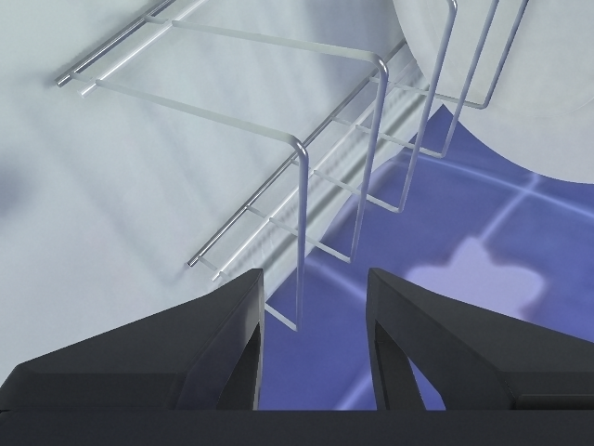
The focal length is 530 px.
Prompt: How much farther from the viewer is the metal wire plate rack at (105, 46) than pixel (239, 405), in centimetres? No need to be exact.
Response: 9cm

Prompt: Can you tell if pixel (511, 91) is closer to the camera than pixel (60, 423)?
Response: no

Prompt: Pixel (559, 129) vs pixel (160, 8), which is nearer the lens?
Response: pixel (160, 8)

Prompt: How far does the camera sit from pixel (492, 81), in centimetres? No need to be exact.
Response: 25cm

